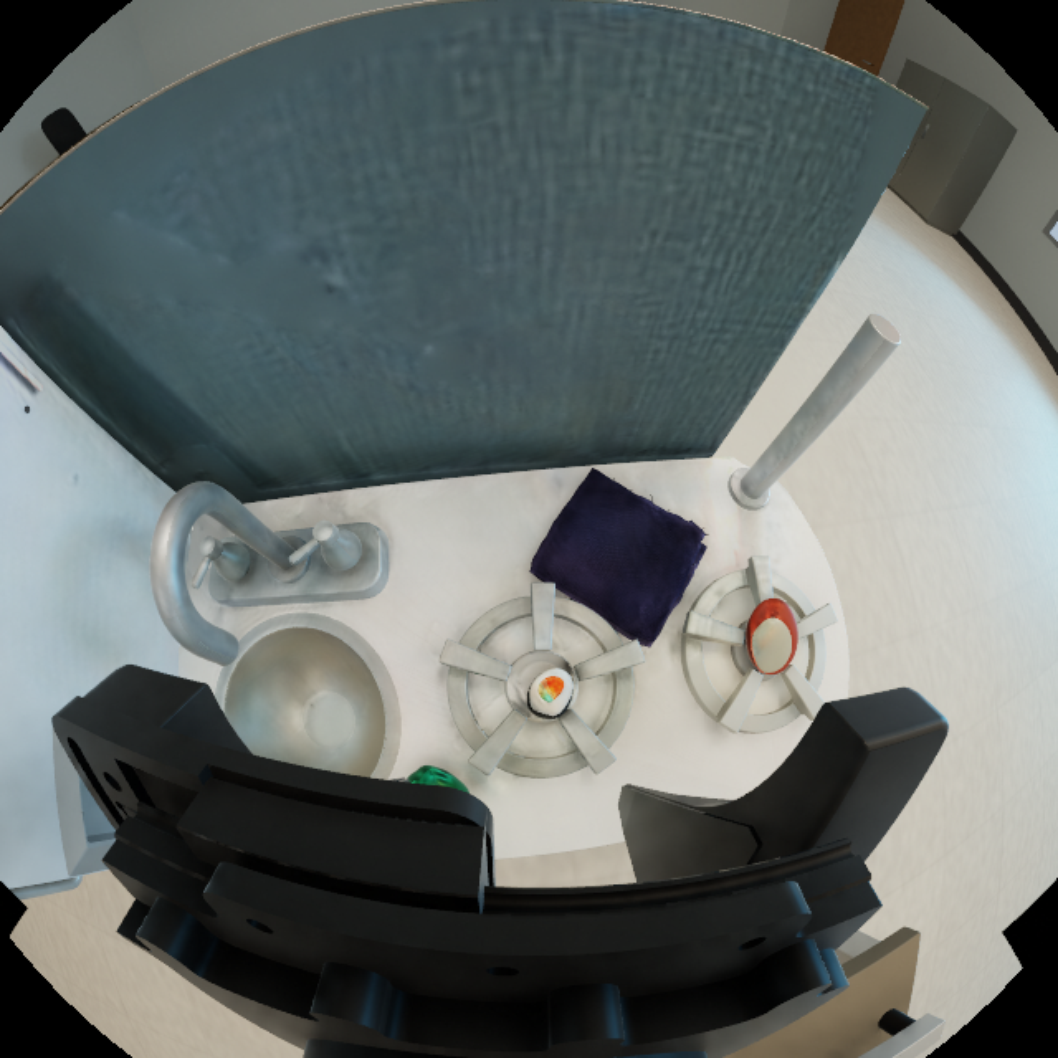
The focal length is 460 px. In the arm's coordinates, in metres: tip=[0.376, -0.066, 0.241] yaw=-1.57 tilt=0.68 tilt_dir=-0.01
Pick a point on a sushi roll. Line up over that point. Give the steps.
Sushi roll: pixel (557, 691)
Where the gripper would land: (516, 753)
Error right in the picture ≈ 0.025 m
Error up in the picture ≈ 0.043 m
Picture right, in the arm's axes = (cos(yaw), sin(yaw)) = (cos(-1.57), sin(-1.57)) = (0.001, -1.000)
Picture up, in the arm's axes = (-sin(yaw), cos(yaw)) = (1.000, 0.001)
Move = error right × picture right + error up × picture up = 0.025 × (0.001, -1.000) + 0.043 × (1.000, 0.001) = (0.043, -0.025) m
Goal = tip + move = (0.376, -0.066) + (0.043, -0.025) = (0.419, -0.091) m
Distance to move = √(0.043² + (-0.025)²) = 0.050 m
Lined up already (within 0.02 m)? 0.050 ≥ 0.02, so no
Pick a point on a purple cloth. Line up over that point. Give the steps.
Purple cloth: pixel (643, 569)
Where the gripper would land: (516, 753)
Error right in the picture ≈ 0.093 m
Error up in the picture ≈ 0.135 m
Picture right, in the arm's axes = (cos(yaw), sin(yaw)) = (cos(-1.57), sin(-1.57)) = (0.001, -1.000)
Picture up, in the arm's axes = (-sin(yaw), cos(yaw)) = (1.000, 0.001)
Move = error right × picture right + error up × picture up = 0.093 × (0.001, -1.000) + 0.135 × (1.000, 0.001) = (0.135, -0.093) m
Goal = tip + move = (0.376, -0.066) + (0.135, -0.093) = (0.511, -0.159) m
Distance to move = √(0.135² + (-0.093)²) = 0.164 m
Lined up already (within 0.02 m)? 0.164 ≥ 0.02, so no
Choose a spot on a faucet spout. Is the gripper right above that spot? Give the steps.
Faucet spout: pixel (190, 500)
Where the gripper would land: (516, 753)
Error right in the picture ≈ -0.171 m
Error up in the picture ≈ 0.116 m
Picture right, in the arm's axes = (cos(yaw), sin(yaw)) = (cos(-1.57), sin(-1.57)) = (0.001, -1.000)
Picture up, in the arm's axes = (-sin(yaw), cos(yaw)) = (1.000, 0.001)
Move = error right × picture right + error up × picture up = -0.171 × (0.001, -1.000) + 0.116 × (1.000, 0.001) = (0.116, 0.171) m
Goal = tip + move = (0.376, -0.066) + (0.116, 0.171) = (0.492, 0.105) m
Distance to move = √(0.116² + 0.171²) = 0.207 m
Lined up (within 0.02 m)? 0.207 ≥ 0.02, so no
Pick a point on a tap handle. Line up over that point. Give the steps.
Tap handle: pixel (334, 544)
Where the gripper would land: (516, 753)
Error right in the picture ≈ -0.128 m
Error up in the picture ≈ 0.133 m
Picture right, in the arm's axes = (cos(yaw), sin(yaw)) = (cos(-1.57), sin(-1.57)) = (0.001, -1.000)
Picture up, in the arm's axes = (-sin(yaw), cos(yaw)) = (1.000, 0.001)
Move = error right × picture right + error up × picture up = -0.128 × (0.001, -1.000) + 0.133 × (1.000, 0.001) = (0.133, 0.128) m
Goal = tip + move = (0.376, -0.066) + (0.133, 0.128) = (0.509, 0.062) m
Distance to move = √(0.133² + 0.128²) = 0.185 m
Lined up already (within 0.02 m)? 0.185 ≥ 0.02, so no
